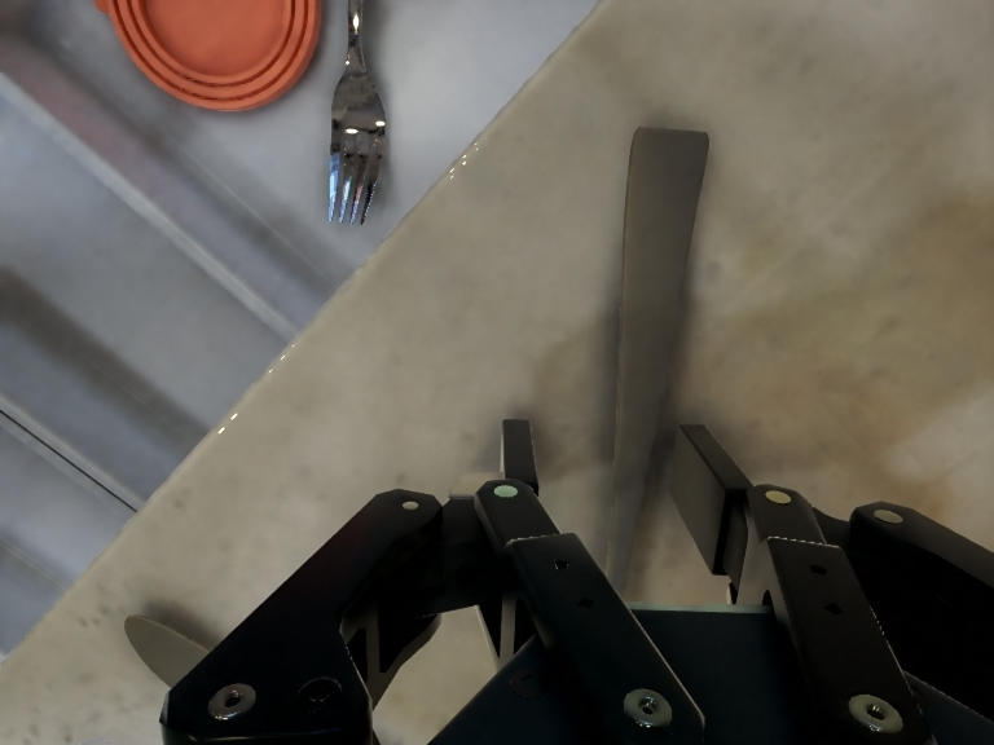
For alignment with the silver fork located at (359,89), what lateral step should the arm take?

Left: 3.5 inches.

Describe the move, relative to the hand, that would put the fingertips at the surface at (141,255).

Left: 8.1 inches, up: 1.2 inches, forward: 6.4 inches.

does the gripper need to shift left to line up with the surface at (121,373)

Yes.

Left or right: where is the surface at (91,79) relative to the jaws?

Left.

10 inches forward along the gripper axis — would that still leave it short of the silver fork located at (359,89)?

No.

What's the image-vertical offset of the silver fork located at (359,89) from the gripper's line in the wrist camera?

Up: 4.2 inches.

